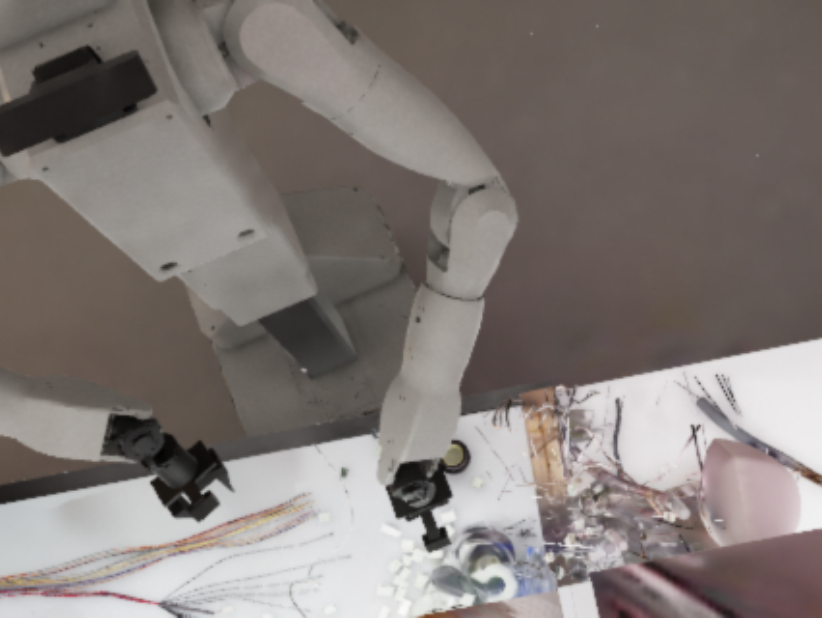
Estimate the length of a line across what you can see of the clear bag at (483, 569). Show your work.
Physical span ~ 8.5 cm
Edge pixels: (469, 582), (507, 550)
Span in pixels = sqrt((507 - 469)**2 + (582 - 550)**2) = 50 px
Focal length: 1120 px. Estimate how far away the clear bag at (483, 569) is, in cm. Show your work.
Distance = focal length * physical span / span in pixels = 1120 * 8.5 / 50 = 190.4 cm
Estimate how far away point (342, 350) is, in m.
2.52
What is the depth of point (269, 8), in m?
1.33
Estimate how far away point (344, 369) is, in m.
2.63
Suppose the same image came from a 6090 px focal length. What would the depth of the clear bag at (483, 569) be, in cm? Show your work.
Distance = focal length * physical span / span in pixels = 6090 * 8.5 / 50 = 1035.3 cm
